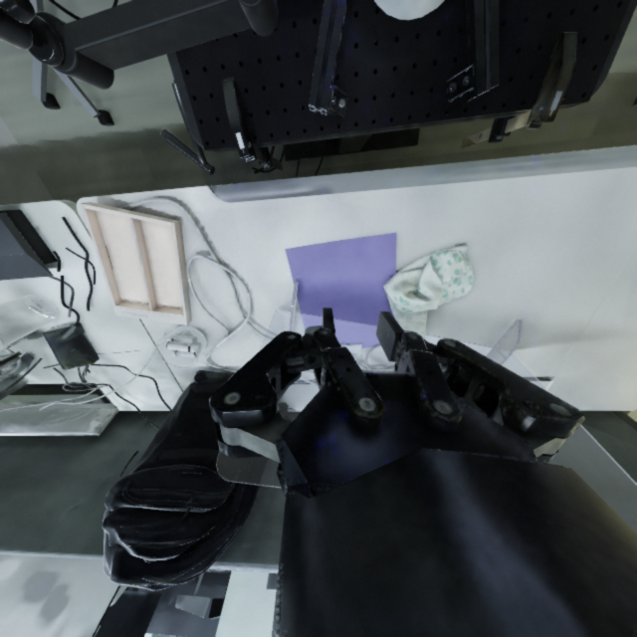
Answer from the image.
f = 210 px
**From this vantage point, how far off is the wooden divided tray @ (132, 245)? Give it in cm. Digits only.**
52.0

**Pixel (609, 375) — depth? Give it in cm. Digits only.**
67.0

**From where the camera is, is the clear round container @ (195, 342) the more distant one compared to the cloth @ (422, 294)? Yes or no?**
Yes.

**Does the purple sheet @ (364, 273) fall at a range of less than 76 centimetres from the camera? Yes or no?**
Yes.

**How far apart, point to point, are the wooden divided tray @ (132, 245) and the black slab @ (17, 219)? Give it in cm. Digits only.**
25.0

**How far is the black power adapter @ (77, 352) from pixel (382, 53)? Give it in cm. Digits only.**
108.5

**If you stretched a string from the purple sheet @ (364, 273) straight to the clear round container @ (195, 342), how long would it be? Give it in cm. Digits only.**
51.5

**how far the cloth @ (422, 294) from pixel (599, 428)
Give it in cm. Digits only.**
88.8

